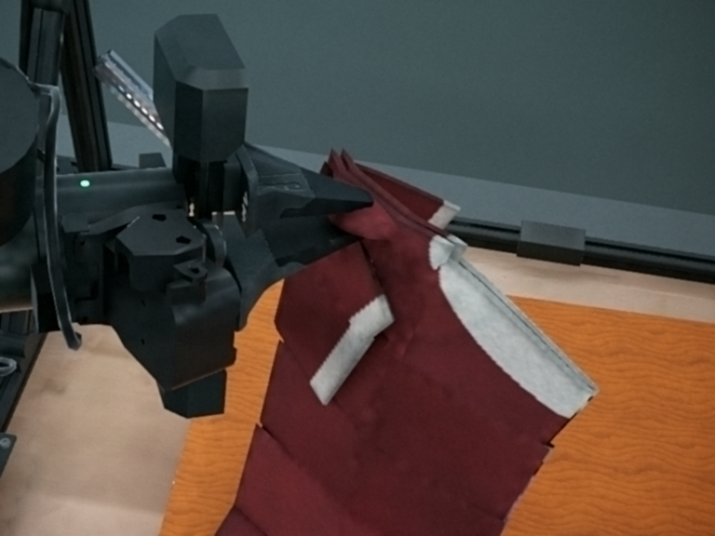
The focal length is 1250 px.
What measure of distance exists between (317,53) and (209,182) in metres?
2.002

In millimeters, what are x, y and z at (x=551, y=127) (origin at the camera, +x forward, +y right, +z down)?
(2389, 371, -268)

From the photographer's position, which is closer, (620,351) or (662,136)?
(620,351)

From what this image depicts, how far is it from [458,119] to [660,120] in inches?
15.46

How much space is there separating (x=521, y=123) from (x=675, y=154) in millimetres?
294

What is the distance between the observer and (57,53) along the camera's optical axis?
1.001m

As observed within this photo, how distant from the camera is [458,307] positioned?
0.590 meters

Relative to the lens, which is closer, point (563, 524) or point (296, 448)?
point (296, 448)

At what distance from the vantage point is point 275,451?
2.545 ft

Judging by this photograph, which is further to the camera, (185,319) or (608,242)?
(608,242)

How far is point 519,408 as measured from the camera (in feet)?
2.002

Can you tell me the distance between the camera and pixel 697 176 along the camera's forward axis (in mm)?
2319

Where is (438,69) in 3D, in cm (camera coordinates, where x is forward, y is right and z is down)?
(248.8, 16.2, -39.6)

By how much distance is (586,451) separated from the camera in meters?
0.934

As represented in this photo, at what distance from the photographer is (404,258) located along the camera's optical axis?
588 millimetres

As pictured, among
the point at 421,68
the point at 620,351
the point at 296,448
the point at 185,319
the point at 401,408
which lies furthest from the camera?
the point at 421,68

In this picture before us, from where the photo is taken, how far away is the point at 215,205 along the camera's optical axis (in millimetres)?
551

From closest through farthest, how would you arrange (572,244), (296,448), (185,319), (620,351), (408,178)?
(185,319), (296,448), (620,351), (572,244), (408,178)

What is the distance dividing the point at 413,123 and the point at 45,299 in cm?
192.3

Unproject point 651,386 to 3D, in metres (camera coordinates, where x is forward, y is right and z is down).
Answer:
(0.976, 0.229, 0.093)

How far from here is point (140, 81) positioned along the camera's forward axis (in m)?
1.107

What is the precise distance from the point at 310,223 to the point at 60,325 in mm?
154

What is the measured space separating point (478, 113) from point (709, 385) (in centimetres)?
148.0
